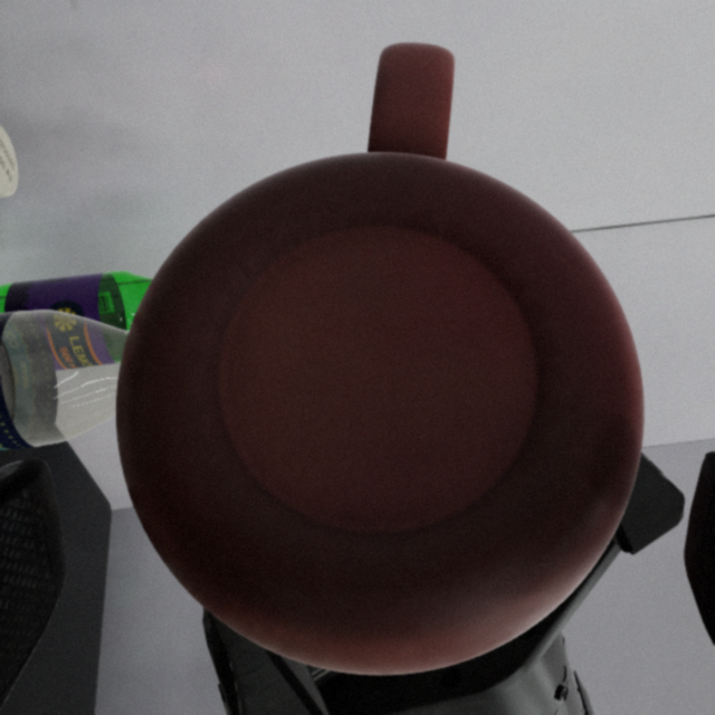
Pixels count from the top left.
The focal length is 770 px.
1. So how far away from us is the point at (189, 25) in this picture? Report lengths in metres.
The point at (189, 25) sits about 0.478 m away.
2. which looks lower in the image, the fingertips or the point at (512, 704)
The point at (512, 704) is lower in the image.
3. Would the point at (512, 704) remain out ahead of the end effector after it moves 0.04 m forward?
yep
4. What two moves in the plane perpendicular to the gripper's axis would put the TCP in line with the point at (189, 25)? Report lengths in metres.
Go 0.117 m left and 0.070 m up.
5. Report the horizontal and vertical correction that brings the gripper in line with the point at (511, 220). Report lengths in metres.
About 0.022 m right and 0.041 m up.
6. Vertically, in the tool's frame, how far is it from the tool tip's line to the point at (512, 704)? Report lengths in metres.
You need 0.115 m down.
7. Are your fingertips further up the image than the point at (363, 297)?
Nope.
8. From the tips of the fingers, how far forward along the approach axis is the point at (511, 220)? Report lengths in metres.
I'd say 0.021 m.
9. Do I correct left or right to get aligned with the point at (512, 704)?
I'm going with right.
